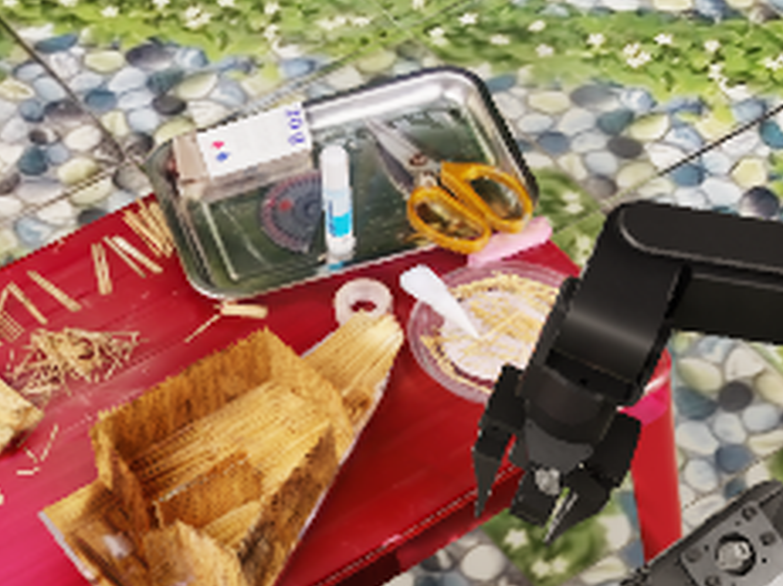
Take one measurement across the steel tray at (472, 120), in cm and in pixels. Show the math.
Physical size ≈ 30.9 cm
Edges: (170, 228), (511, 135)
Size in pixels = √((511 − 170)² + (228 − 135)²) = 353 px
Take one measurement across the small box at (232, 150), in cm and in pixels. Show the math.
Physical size ≈ 11.8 cm
Edges: (176, 165), (308, 130)
Size in pixels = √((308 − 176)² + (165 − 130)²) = 137 px
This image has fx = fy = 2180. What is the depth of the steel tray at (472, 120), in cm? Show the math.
Depth = focal length × physical size / size in pixels = 2180 × 30.9 / 353 = 190.8 cm
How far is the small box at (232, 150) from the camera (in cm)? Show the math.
Depth = focal length × physical size / size in pixels = 2180 × 11.8 / 137 = 187.8 cm
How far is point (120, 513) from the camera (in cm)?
167.3
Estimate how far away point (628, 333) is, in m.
1.360
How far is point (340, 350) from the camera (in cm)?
175.9
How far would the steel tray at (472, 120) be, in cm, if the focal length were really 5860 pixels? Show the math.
Depth = focal length × physical size / size in pixels = 5860 × 30.9 / 353 = 513.0 cm
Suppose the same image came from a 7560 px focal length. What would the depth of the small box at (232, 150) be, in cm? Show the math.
Depth = focal length × physical size / size in pixels = 7560 × 11.8 / 137 = 651.2 cm
